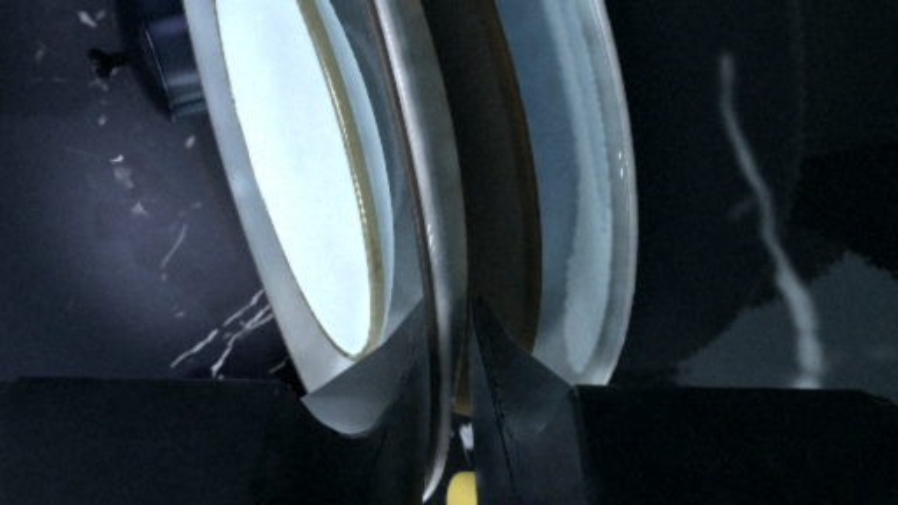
the pot lid at (132,56) left/right of gripper ... left
the saucer at (320,183) lateral displacement from the fingertips (centimeters) ... 4.9 left
approach-axis distance from fingertips to the saucer at (320,183) (centimeters) ... 7.7
depth of the pot lid at (132,56) (centimeters) ... 45.0
